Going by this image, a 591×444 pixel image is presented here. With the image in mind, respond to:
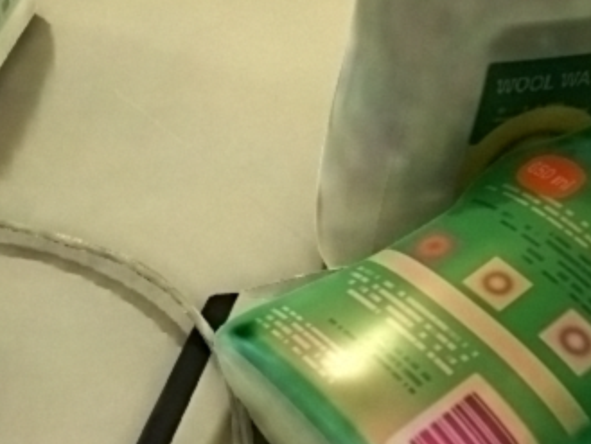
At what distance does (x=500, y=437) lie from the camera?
0.702ft

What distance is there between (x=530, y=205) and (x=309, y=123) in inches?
8.75

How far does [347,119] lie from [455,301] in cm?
10.0

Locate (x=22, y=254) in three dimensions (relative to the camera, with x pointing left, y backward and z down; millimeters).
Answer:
(124, -362, 15)

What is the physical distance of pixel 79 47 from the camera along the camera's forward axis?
1.722 feet

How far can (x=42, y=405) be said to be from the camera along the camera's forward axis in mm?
293

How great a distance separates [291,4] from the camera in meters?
0.599

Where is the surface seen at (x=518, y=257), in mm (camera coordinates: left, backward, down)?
(-68, -250, 12)

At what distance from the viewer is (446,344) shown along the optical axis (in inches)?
9.11

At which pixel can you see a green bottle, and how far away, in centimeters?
[414, 383], 22.4 centimeters

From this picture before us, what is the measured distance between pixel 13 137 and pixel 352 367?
28.2cm

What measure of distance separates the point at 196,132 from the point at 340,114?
0.153 m

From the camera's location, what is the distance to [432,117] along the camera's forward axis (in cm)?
29.0

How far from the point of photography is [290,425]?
0.777 ft

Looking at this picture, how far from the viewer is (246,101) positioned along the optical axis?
19.11 inches
